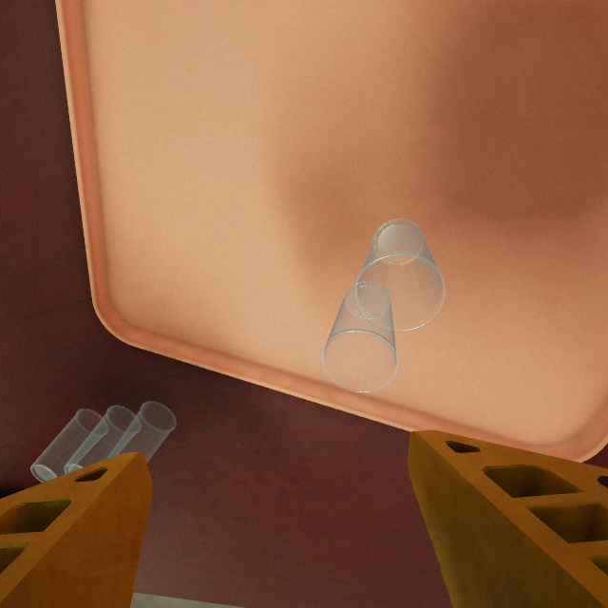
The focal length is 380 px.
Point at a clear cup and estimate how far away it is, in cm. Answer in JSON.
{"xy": [387, 286], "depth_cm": 17.1}
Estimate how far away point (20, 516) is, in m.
0.071
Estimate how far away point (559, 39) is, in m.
0.134
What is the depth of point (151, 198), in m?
0.208
